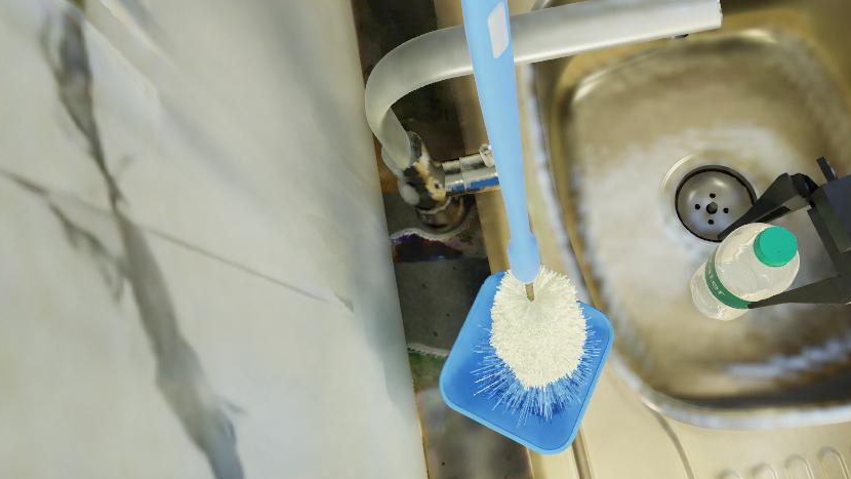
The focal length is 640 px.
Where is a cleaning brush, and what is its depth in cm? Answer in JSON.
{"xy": [546, 316], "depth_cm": 26.8}
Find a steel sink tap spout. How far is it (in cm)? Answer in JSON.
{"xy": [548, 30], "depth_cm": 28.6}
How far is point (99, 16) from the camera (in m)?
0.190
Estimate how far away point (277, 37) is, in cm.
35.0
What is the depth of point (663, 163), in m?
0.700
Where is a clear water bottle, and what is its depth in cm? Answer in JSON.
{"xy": [738, 272], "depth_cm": 48.4}
